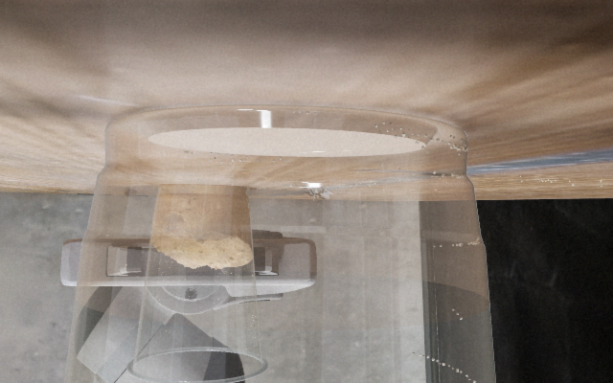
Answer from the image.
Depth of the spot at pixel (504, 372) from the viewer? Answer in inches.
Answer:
30.3 in.
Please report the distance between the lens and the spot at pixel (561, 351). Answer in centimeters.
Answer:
The camera is 64.6 cm from the spot at pixel (561, 351).
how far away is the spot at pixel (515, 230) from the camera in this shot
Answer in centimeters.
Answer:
About 73.9 cm from the camera.
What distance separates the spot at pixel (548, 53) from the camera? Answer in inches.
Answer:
I'd estimate 2.0 in.
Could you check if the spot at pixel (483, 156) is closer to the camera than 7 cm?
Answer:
No
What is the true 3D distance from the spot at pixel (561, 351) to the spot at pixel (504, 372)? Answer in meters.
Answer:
They're about 0.138 m apart.
